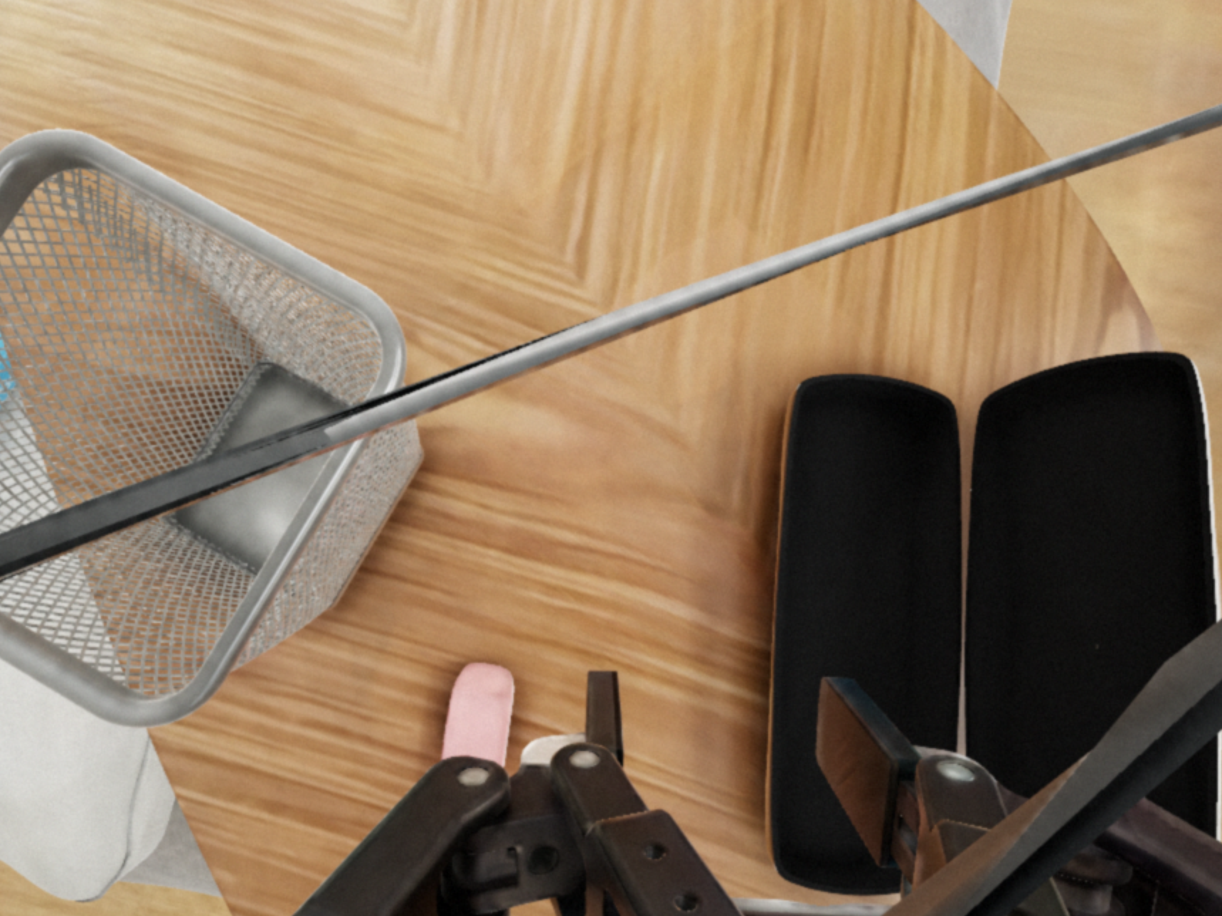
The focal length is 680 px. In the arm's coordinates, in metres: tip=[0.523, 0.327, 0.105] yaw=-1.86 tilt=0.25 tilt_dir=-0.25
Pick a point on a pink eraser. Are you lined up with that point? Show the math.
Pink eraser: at (465, 724)
Going straight down, the gripper lands at: (675, 660)
Error right in the image ~ -0.070 m
Error up in the image ~ -0.021 m
Image right, in the arm's axes = (cos(yaw), sin(yaw)) = (cos(-1.86), sin(-1.86)) = (-0.285, -0.958)
Image up, in the arm's axes = (-sin(yaw), cos(yaw)) = (0.958, -0.285)
Move = error right * image right + error up * image up = -0.070 * (-0.285, -0.958) + (-0.021) * (0.958, -0.285) = (0.000, 0.073) m
Target = tip + move = (0.523, 0.327) + (0.000, 0.073) = (0.523, 0.400) m
Length of the move = sqrt(0.000**2 + 0.073**2) = 0.073 m
Lined up (within 0.02 m)? 0.073 >= 0.02, so no
